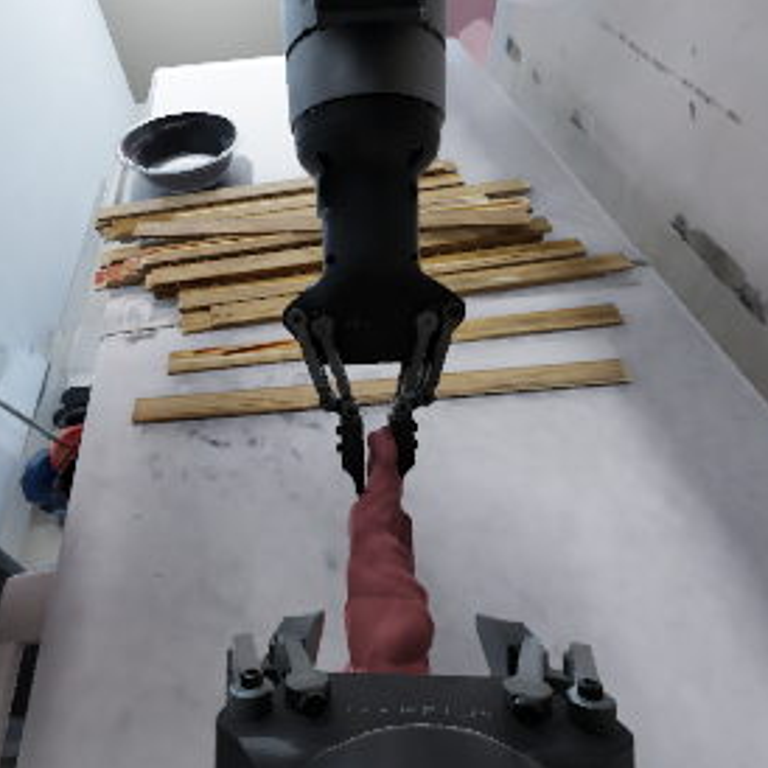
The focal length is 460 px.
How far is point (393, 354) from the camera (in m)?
0.239
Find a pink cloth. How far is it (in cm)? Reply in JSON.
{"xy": [382, 567], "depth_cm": 22.5}
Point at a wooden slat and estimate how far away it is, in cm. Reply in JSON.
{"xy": [158, 276], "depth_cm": 56.5}
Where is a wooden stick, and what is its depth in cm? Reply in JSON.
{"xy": [528, 329], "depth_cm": 51.4}
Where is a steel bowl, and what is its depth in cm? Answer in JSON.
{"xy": [180, 161], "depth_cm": 76.0}
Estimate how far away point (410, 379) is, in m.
0.236
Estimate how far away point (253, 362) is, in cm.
50.2
